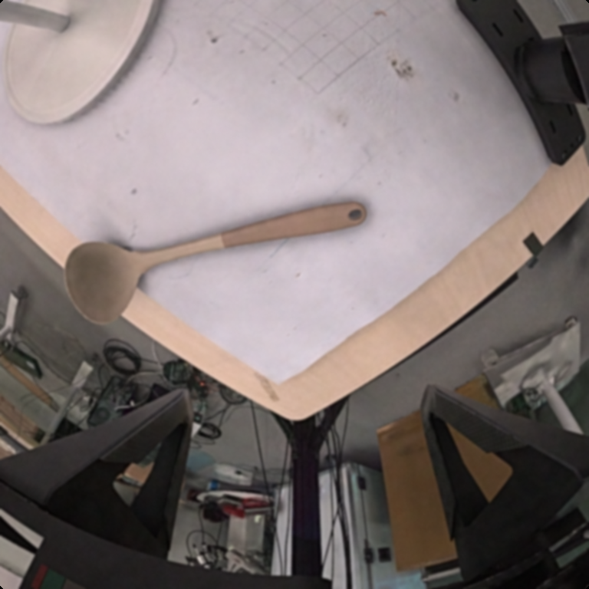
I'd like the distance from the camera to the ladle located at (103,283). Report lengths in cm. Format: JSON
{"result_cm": 26.5}
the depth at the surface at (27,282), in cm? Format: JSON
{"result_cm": 101.2}
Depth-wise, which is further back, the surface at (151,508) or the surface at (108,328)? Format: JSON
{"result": "surface at (108,328)"}
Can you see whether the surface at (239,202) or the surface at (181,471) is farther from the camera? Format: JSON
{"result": "surface at (239,202)"}
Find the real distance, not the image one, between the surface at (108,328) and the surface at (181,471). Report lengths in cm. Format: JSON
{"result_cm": 136.1}
